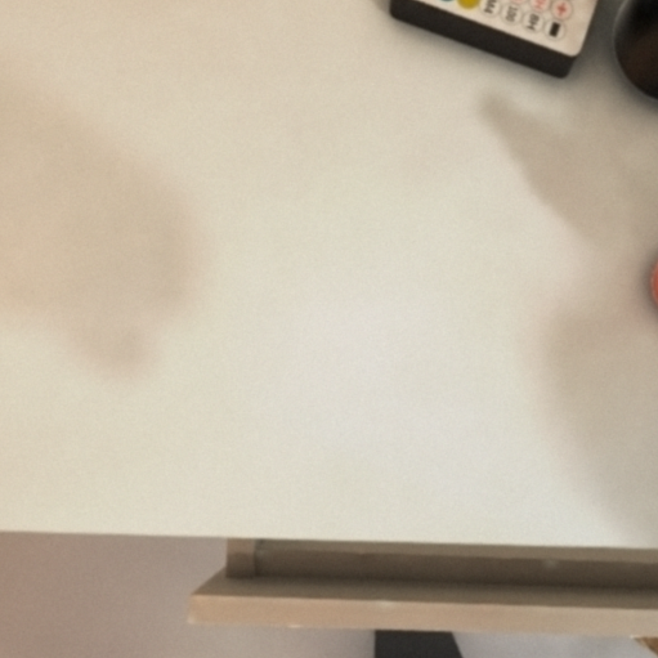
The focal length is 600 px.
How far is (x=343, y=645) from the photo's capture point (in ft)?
3.369

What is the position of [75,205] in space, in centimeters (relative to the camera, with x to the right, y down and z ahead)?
(-9.7, -4.5, 25.9)

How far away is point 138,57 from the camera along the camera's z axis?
0.269 metres

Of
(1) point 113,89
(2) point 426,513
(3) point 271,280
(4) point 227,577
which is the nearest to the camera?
(2) point 426,513

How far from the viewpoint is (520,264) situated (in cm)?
24.1

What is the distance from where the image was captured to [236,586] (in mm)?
276

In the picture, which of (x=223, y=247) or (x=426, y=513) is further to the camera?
(x=223, y=247)

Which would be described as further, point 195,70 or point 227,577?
point 227,577

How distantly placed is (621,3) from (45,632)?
1240 mm

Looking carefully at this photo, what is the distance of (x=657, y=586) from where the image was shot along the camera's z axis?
0.274m

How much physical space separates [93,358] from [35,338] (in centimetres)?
2.4

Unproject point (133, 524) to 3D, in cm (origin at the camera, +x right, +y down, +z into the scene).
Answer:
(-7.4, 7.7, 23.1)

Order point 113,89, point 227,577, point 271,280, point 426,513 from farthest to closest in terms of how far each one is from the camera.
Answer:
point 227,577 > point 113,89 > point 271,280 > point 426,513

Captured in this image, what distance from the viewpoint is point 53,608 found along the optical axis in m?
1.083

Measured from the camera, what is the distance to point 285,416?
0.235 meters

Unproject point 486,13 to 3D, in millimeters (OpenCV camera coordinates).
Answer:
(63, -118, 245)

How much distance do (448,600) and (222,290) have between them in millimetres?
168

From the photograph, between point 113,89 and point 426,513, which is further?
point 113,89

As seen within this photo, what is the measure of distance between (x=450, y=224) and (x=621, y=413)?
4.05 inches

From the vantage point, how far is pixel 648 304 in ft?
0.766

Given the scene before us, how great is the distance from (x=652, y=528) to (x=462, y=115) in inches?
7.23

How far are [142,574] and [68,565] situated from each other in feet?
0.435

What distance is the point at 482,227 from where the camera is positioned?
24.5 cm
